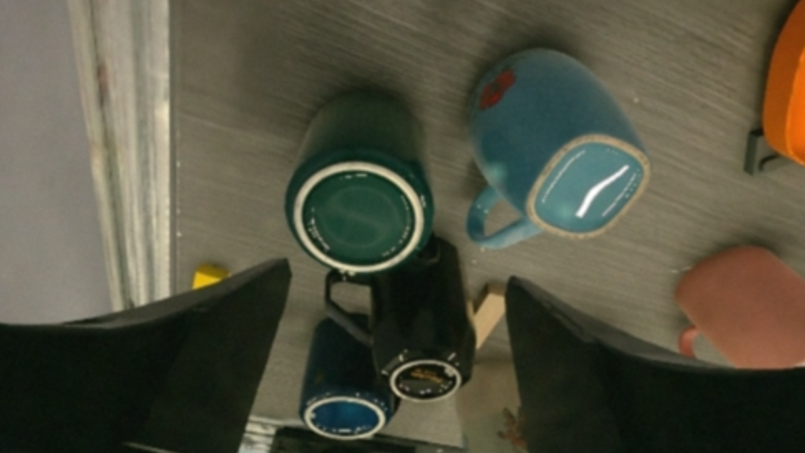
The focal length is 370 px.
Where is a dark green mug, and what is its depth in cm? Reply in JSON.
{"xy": [370, 185], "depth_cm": 19.2}
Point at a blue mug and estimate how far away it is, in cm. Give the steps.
Position in the image: (518, 110)
Edge pixels: (470, 149), (643, 146)
Apparent size = sqrt((643 - 470)^2 + (149 - 146)^2) = 173 px
Physical size: about 9.4 cm
Depth = focal length * physical size / apparent size = 370 * 9.4 / 173 = 20.1 cm
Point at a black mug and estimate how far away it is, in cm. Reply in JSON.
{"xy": [435, 342], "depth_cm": 23.5}
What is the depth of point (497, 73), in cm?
22.0
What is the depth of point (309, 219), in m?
0.203
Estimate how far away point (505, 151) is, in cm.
18.9
